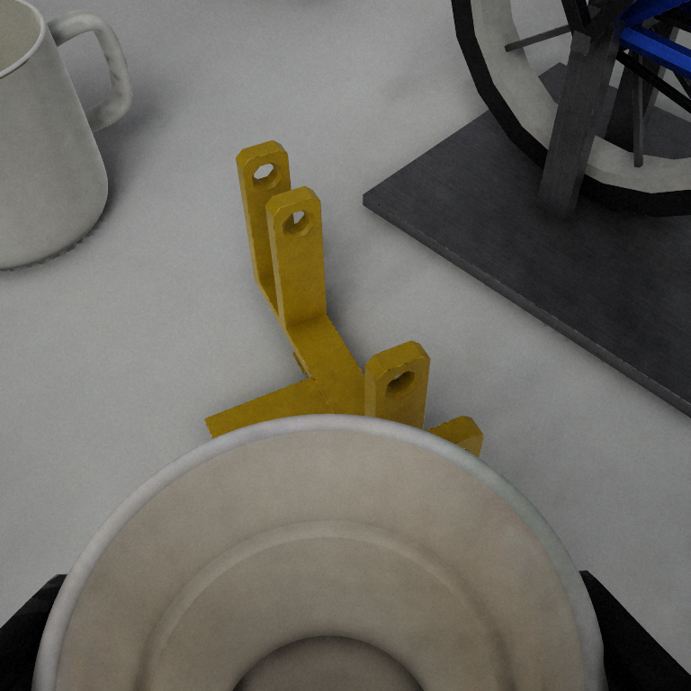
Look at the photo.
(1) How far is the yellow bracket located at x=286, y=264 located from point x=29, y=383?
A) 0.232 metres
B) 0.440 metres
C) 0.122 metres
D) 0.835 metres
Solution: C)
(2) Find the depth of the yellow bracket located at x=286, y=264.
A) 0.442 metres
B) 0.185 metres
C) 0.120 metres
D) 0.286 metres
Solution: D)
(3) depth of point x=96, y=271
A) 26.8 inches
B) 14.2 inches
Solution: B)
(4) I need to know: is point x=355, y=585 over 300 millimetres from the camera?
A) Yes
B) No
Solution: B)
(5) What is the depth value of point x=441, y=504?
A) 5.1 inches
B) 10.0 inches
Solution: A)
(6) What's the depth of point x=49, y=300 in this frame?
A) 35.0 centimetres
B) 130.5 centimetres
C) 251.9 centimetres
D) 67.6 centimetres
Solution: A)
